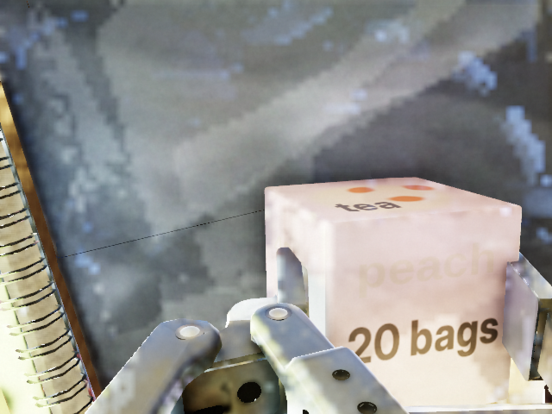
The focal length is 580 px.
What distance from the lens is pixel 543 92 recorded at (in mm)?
190

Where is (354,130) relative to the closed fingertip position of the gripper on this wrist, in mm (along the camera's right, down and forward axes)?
(-7, -44, 21)

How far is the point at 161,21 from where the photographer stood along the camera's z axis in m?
0.186

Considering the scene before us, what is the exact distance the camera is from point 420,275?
14.2cm

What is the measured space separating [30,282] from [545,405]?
0.152 m

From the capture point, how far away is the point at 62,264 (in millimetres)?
202

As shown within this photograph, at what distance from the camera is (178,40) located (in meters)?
0.187

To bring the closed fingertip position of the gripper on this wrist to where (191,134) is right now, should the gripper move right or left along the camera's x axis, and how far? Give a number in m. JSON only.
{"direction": "left", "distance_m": 0.061}

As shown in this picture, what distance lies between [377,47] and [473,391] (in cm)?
10.8

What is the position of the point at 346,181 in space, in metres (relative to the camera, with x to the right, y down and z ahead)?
(0.023, -0.008, 0.190)

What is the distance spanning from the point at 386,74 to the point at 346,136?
24 millimetres

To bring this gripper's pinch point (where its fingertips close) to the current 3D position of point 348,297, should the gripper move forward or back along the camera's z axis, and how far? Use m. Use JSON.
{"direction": "back", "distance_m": 0.033}

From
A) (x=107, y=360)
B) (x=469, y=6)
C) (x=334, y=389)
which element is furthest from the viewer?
(x=107, y=360)

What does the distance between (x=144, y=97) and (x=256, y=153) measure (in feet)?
0.135

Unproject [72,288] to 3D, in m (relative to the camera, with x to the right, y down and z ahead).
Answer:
(-0.072, 0.029, 0.203)

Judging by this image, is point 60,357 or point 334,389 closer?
point 334,389

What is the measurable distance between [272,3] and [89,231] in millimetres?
98

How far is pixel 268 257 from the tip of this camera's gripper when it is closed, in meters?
0.038

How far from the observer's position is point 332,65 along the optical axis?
0.188 meters

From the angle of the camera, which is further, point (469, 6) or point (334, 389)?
point (469, 6)

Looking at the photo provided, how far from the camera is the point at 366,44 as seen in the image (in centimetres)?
18.6

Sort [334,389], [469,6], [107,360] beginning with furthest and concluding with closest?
[107,360] → [469,6] → [334,389]

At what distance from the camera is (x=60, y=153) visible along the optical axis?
0.194 metres

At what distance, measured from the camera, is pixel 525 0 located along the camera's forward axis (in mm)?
183

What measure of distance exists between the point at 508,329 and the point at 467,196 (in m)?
0.037

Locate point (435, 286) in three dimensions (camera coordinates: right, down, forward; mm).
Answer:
(40, 20, 144)

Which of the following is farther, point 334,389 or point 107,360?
point 107,360
